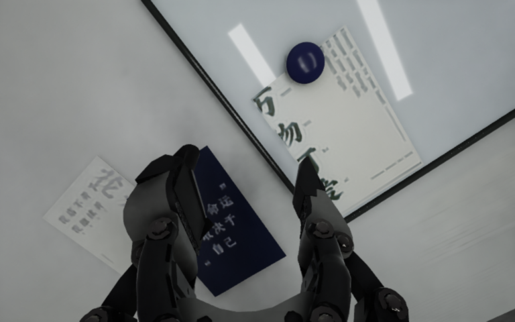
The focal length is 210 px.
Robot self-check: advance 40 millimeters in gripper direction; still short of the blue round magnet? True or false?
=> True.
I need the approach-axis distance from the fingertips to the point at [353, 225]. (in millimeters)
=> About 13 millimeters.
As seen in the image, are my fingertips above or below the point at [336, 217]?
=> Above.
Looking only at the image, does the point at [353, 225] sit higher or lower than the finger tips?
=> Lower.
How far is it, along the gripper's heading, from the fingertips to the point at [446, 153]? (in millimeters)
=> About 41 millimeters.
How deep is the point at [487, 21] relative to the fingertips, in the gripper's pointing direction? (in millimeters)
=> About 91 millimeters.
